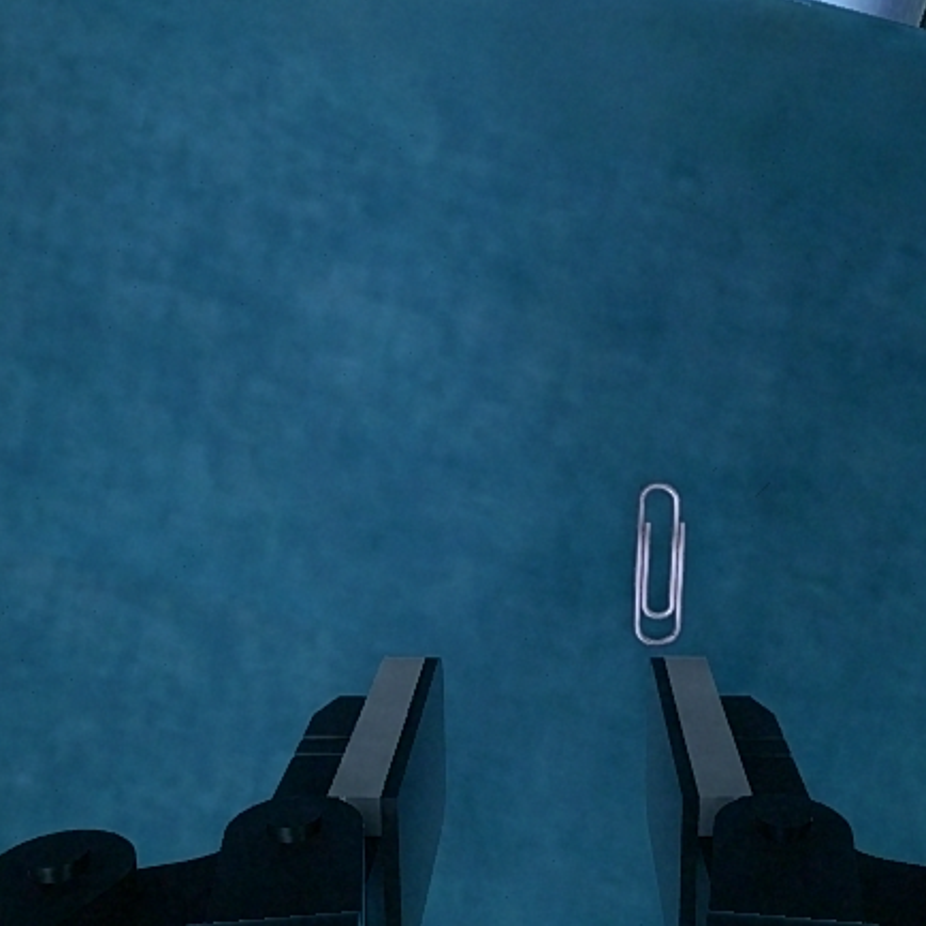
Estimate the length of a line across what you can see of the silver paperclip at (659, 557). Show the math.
Physical span ≈ 2.8 cm
Endpoints: (656, 646), (662, 482)
Apparent span = sqrt((662 - 656)^2 + (646 - 482)^2) = 164 px
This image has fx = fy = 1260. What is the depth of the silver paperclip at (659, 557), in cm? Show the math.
Depth = focal length * physical span / apparent span = 1260 * 2.8 / 164 = 21.5 cm
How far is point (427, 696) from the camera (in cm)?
13.9
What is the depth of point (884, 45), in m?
0.197
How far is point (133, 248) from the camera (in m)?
0.202
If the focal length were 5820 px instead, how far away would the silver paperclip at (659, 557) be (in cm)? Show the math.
Depth = focal length * physical span / apparent span = 5820 * 2.8 / 164 = 99.4 cm
